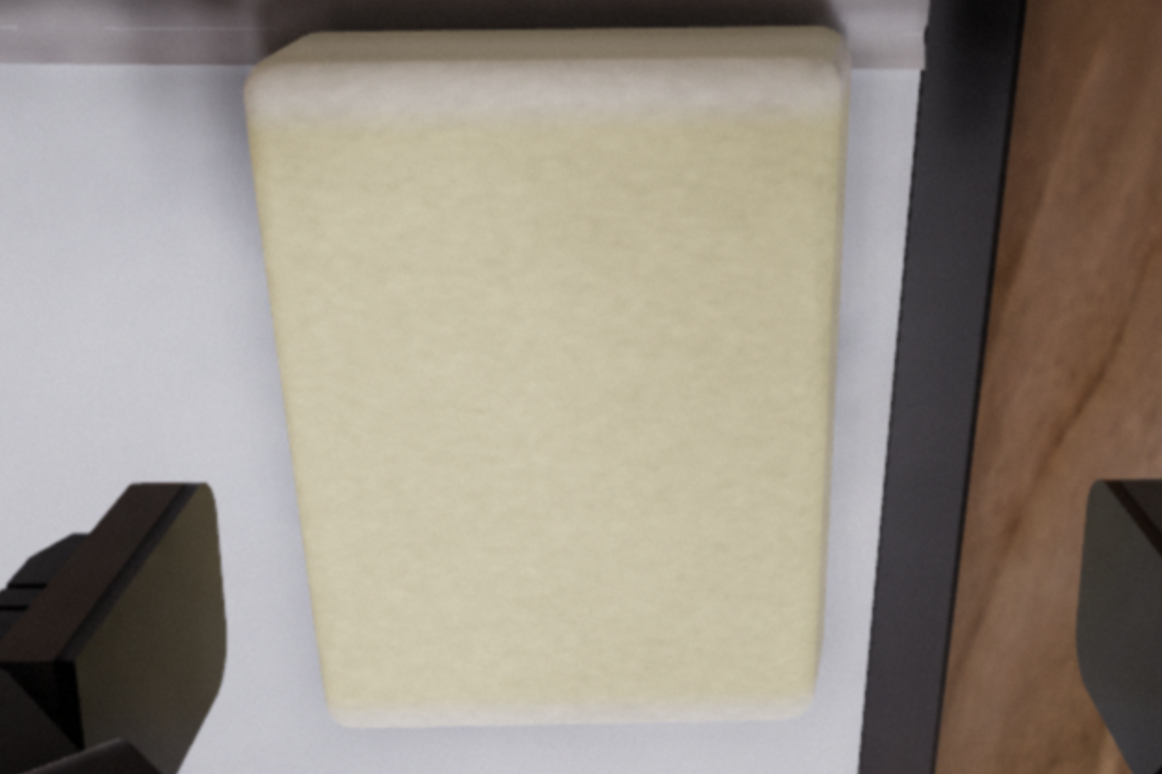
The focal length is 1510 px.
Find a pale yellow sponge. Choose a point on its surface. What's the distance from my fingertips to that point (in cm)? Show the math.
Where the fingertips would meet: pixel (652, 544), depth ≈ 15.6 cm
Pale yellow sponge: pixel (457, 320), depth ≈ 19.2 cm
Forward = object depth - fingertip depth = 19.2 - 15.6 = 3.6 cm
Right of the fingertips ≈ -2.5 cm
Down from the fingertips ≈ -2.3 cm
Straight-line distance = √(forward² + right² + down²) = √(3.6² + (-2.5)² + (-2.3)²) = 4.9 cm
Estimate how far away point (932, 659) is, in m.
0.241
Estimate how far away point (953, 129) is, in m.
0.202
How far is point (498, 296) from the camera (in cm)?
19.1
